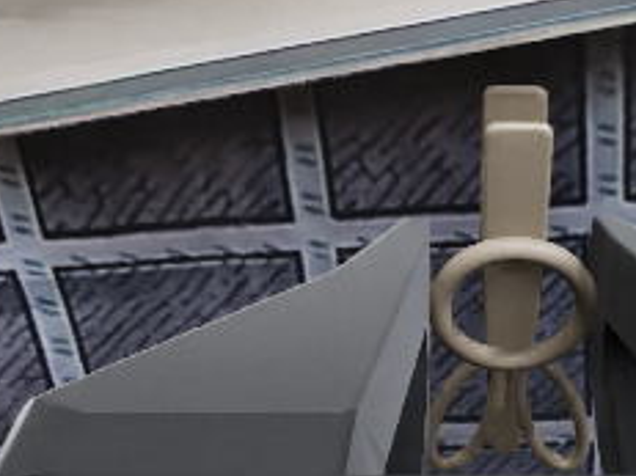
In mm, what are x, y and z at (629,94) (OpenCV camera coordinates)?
(44, -20, 163)

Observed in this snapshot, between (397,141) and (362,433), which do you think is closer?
(362,433)

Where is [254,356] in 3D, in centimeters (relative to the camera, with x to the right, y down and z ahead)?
(-0.4, 0.7, 7.6)

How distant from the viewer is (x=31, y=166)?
0.177 meters

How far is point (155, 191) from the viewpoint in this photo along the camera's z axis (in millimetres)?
178

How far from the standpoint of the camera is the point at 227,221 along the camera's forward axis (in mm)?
180

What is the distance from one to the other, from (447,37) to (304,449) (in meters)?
0.067

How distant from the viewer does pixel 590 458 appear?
197mm

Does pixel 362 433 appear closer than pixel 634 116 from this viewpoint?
Yes

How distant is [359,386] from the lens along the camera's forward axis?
69mm

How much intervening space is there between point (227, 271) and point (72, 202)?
0.98 inches

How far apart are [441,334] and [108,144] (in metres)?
0.064

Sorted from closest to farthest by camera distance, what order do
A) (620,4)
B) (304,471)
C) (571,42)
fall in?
(304,471) < (620,4) < (571,42)

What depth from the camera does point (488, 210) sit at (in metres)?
0.127

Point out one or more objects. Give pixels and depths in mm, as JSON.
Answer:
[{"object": "beige rabbit hair clip", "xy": [518, 111], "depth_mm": 127}]

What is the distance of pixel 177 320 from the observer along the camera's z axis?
0.191 meters

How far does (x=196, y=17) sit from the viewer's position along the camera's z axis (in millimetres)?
143

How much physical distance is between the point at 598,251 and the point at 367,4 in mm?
38
